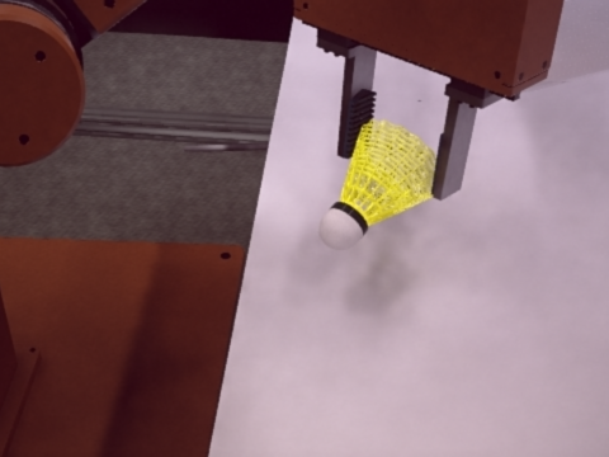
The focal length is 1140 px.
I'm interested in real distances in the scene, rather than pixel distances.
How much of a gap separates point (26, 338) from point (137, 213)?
61.2 cm

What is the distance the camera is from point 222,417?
64.0 centimetres

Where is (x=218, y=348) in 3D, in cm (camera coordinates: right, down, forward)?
(-9.1, 12.7, 120.2)

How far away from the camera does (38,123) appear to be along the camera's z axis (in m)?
0.461

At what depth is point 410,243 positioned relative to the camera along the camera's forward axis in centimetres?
76.3

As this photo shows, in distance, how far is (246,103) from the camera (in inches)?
81.58

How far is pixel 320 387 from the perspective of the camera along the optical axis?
657 mm

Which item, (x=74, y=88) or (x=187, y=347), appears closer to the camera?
(x=74, y=88)

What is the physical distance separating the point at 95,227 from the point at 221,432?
1.195m

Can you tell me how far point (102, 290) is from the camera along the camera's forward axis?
1.279 metres

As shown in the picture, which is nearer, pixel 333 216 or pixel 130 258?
pixel 333 216

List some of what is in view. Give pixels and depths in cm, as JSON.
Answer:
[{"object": "yellow shuttlecock", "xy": [340, 236], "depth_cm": 68.5}]

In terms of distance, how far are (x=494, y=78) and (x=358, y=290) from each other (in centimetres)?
17.1

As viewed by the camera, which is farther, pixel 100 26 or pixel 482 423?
pixel 482 423

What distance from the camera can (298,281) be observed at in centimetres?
73.4

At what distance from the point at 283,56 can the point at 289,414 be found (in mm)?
1626

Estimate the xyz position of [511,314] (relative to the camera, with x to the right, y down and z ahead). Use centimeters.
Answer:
(12.8, 5.3, 70.5)

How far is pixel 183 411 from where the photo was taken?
113.2cm
